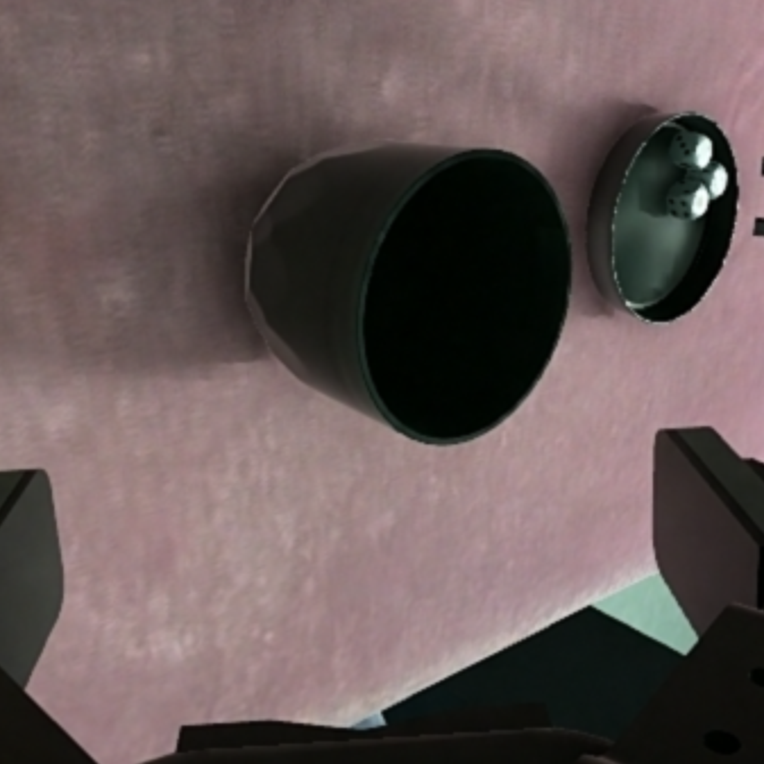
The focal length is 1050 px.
Q: Measured side to side, is the black container located at (x=359, y=245) larger than 4.2 centimetres?
a. No b. Yes
A: b
